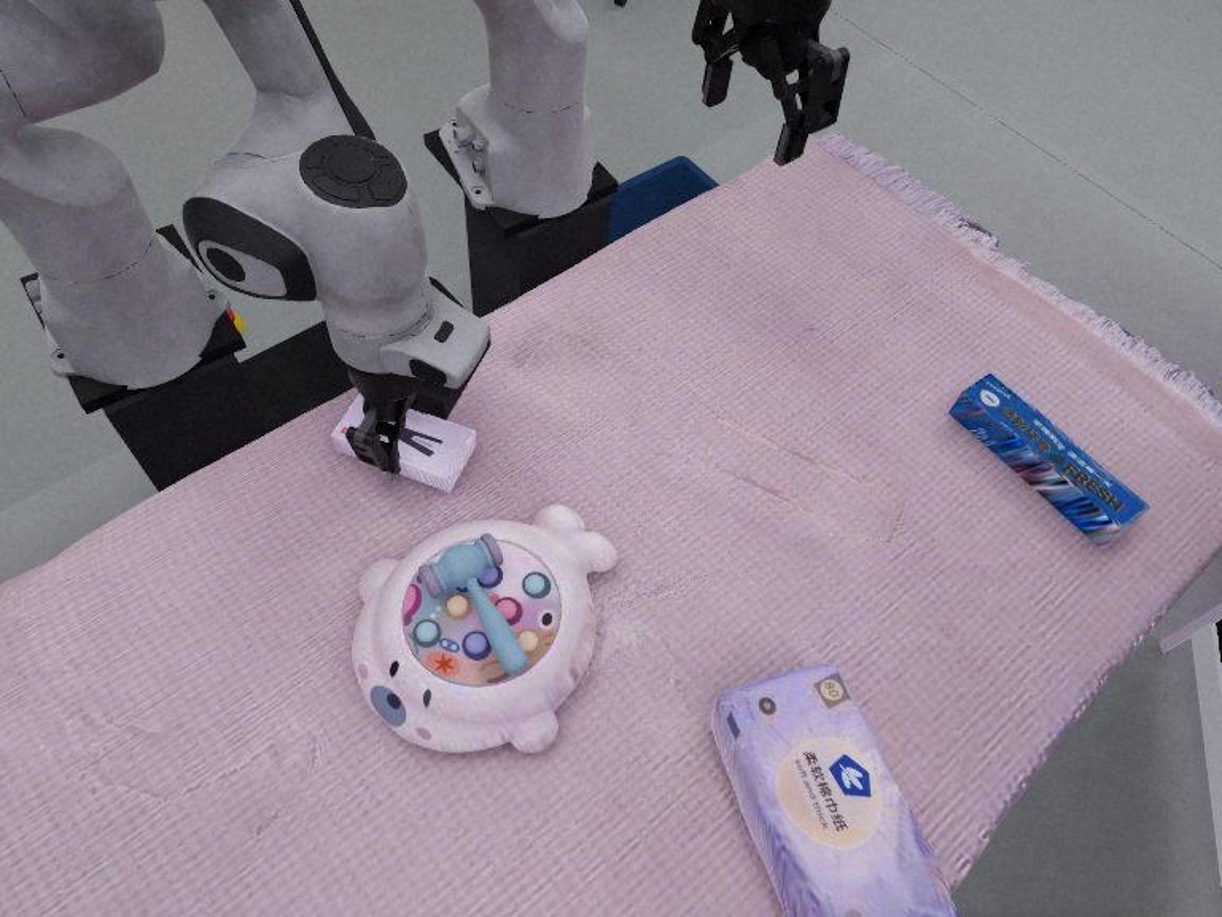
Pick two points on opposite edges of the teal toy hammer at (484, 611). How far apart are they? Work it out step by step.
Actual size ≈ 12.1 cm
Edge pixels: (452, 547), (515, 673)
Size in pixels = √((515 - 452)² + (673 - 547)²) = 141 px
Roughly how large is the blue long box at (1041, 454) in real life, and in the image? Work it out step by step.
Actual size ≈ 21.2 cm
Edge pixels: (966, 388), (1127, 530)
Size in pixels = √((1127 - 966)² + (530 - 388)²) = 215 px
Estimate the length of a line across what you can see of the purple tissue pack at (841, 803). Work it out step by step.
Actual size ≈ 11.9 cm
Edge pixels: (754, 841), (893, 781)
Size in pixels = √((893 - 754)² + (841 - 781)²) = 151 px
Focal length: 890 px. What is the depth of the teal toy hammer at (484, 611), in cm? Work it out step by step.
Distance from the camera = focal length × actual size / size in pixels = 890 × 12.1 / 141 = 76.4 cm
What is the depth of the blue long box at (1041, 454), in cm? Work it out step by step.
Distance from the camera = focal length × actual size / size in pixels = 890 × 21.2 / 215 = 87.8 cm
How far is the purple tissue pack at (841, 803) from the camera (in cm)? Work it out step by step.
Distance from the camera = focal length × actual size / size in pixels = 890 × 11.9 / 151 = 70.1 cm
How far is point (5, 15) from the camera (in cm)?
62.8
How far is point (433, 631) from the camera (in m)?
0.759
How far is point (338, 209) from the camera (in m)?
0.598
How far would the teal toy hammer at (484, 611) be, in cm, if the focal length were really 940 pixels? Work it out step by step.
Distance from the camera = focal length × actual size / size in pixels = 940 × 12.1 / 141 = 80.7 cm
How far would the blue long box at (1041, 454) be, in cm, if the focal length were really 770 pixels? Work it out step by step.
Distance from the camera = focal length × actual size / size in pixels = 770 × 21.2 / 215 = 75.9 cm
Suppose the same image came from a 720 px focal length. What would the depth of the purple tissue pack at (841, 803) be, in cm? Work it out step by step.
Distance from the camera = focal length × actual size / size in pixels = 720 × 11.9 / 151 = 56.7 cm
